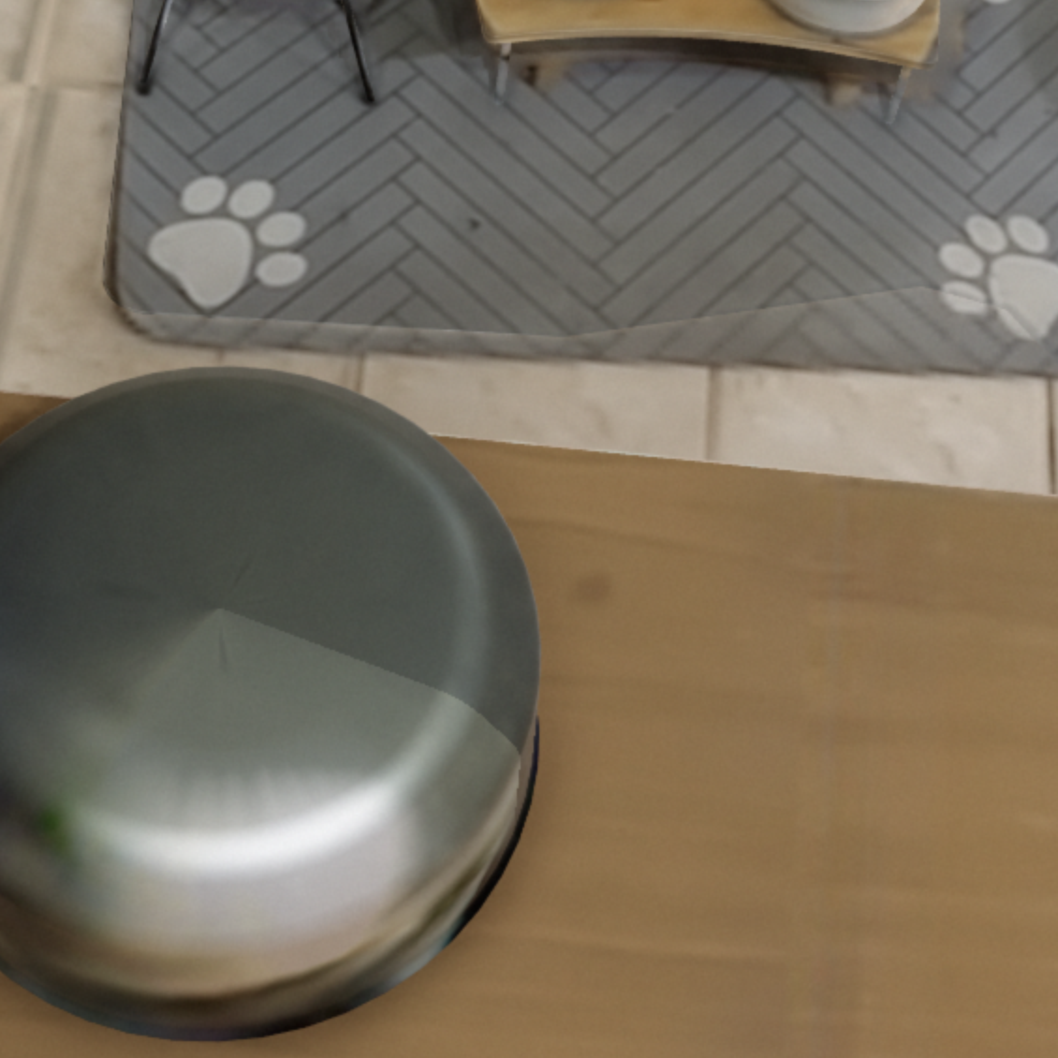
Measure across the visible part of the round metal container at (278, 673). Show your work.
Real size: about 12.4 cm
Opposite edges: (212, 367), (212, 1040)
Apparent size = 1040 - 367 = 673 px
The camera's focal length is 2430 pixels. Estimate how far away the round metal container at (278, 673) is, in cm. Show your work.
Distance = focal length * real size / apparent size = 2430 * 12.4 / 673 = 44.8 cm
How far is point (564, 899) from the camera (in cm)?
47.9
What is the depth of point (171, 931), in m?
0.41
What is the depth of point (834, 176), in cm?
150.6
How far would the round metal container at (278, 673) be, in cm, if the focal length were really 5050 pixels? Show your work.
Distance = focal length * real size / apparent size = 5050 * 12.4 / 673 = 93.0 cm
